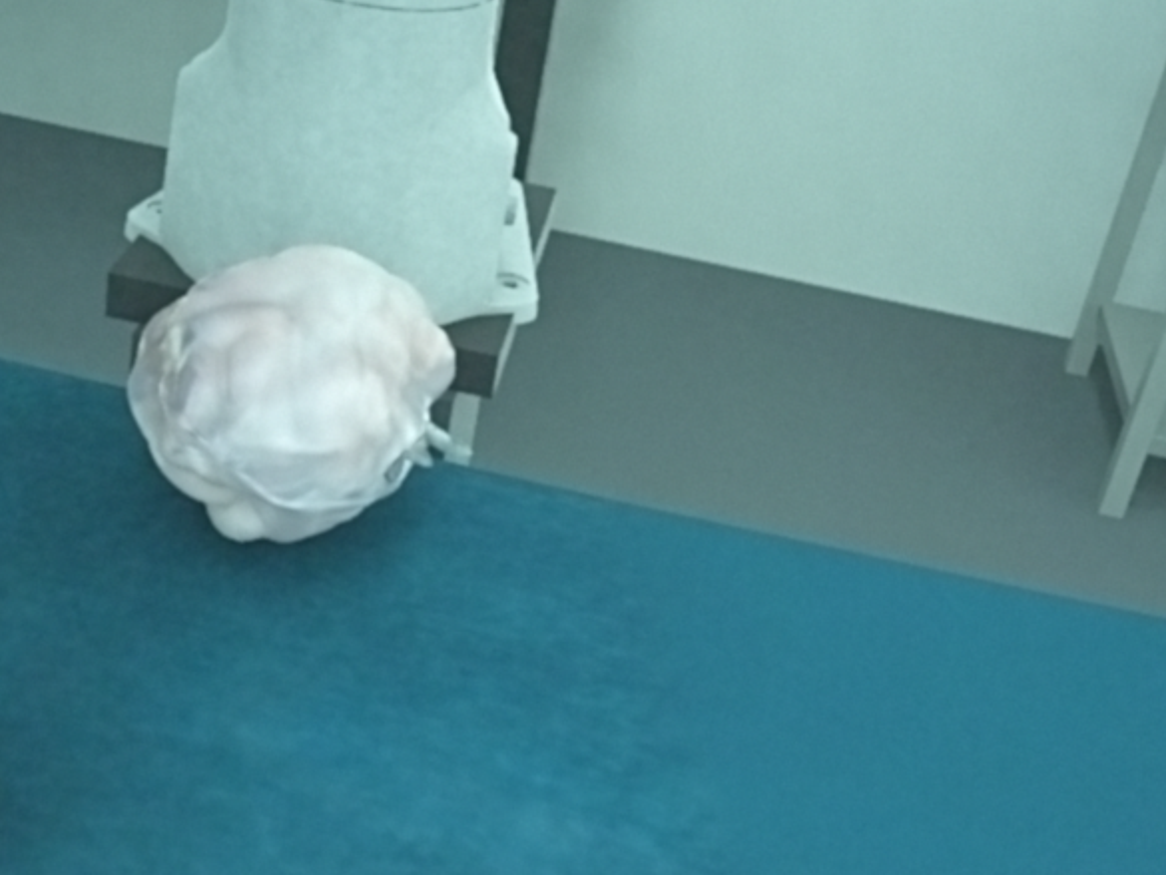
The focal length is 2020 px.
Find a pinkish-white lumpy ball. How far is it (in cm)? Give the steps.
Location: (286, 427)
Edge pixels: (155, 458), (432, 320)
Apparent span = √((432 - 155)² + (458 - 320)²) = 309 px
Physical span ≈ 11.1 cm
Depth = focal length · physical span / apparent span = 2020 · 11.1 / 309 = 72.6 cm
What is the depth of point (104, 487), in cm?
74.8
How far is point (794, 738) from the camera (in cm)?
69.0
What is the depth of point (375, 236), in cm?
83.9
